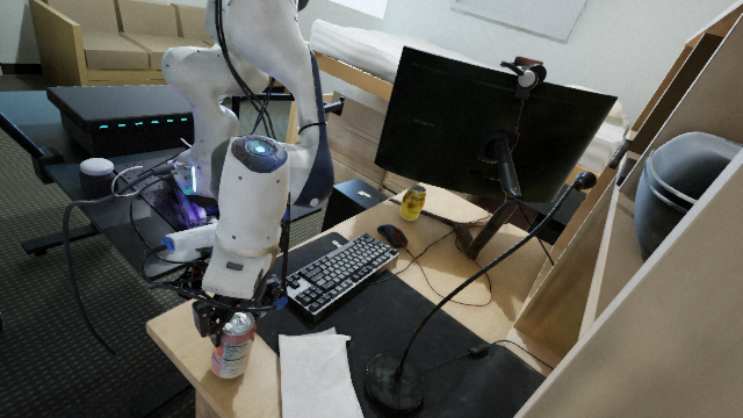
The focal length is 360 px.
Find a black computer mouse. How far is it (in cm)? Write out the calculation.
Pixel: (395, 236)
Opposite edges: (381, 224), (403, 246)
Apparent size = √((403 - 381)² + (246 - 224)²) = 31 px
True size ≈ 10.3 cm
Depth = focal length · true size / apparent size = 360 · 10.3 / 31 = 119.6 cm
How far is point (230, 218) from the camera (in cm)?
45.3
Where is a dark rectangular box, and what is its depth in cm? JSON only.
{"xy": [141, 106], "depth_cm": 123.8}
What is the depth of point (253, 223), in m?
0.455
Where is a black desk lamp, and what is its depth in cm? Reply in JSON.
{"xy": [406, 382], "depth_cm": 70.8}
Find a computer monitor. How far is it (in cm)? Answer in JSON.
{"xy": [477, 116], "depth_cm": 112.1}
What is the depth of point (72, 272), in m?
1.027
